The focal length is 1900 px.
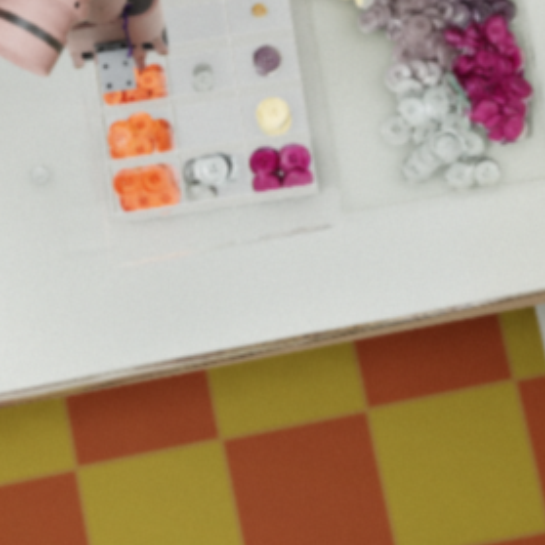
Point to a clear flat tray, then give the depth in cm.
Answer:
[348, 131], 168.4 cm

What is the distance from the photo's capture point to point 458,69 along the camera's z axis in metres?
1.669

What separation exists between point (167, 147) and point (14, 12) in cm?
43.6

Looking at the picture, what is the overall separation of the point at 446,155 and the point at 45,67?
19.40 inches

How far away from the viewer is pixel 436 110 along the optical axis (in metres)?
1.668

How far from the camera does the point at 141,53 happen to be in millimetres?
1554

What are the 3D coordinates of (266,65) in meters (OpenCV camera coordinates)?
(-0.005, -0.185, 1.691)

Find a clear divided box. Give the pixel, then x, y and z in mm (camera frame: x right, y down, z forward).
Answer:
(223, 116), at (-43, -139, 1690)

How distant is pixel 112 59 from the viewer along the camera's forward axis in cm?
149.6

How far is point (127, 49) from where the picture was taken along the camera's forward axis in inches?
58.82

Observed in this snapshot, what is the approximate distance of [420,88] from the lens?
1.678 m

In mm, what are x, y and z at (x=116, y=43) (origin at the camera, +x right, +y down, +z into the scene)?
(-122, -179, 1479)

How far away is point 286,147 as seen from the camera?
1.670 m

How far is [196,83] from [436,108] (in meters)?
0.213

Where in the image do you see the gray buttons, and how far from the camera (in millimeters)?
[219,165], 1663 millimeters

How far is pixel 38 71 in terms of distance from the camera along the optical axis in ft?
4.212
